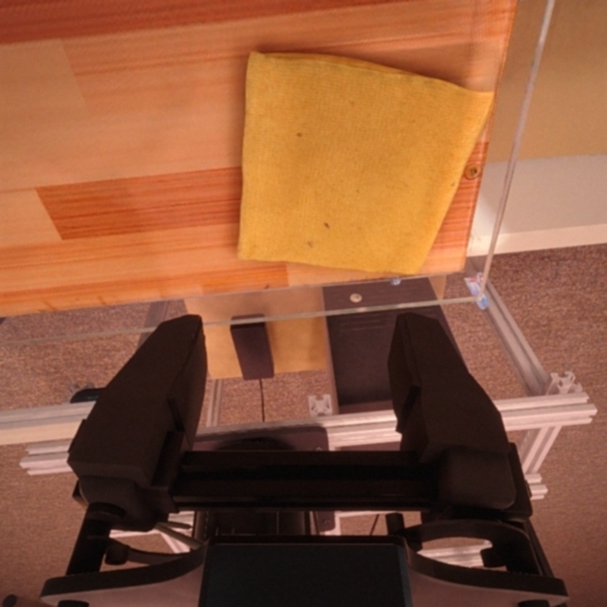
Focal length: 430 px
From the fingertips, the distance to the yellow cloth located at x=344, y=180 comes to 4.0 inches.
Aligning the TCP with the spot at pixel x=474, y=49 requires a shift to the right.
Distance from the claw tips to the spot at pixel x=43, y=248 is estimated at 6.9 inches.
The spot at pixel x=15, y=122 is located 6.5 inches from the end effector's fingertips.
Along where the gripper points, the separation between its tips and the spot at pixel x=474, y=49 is 4.6 inches.
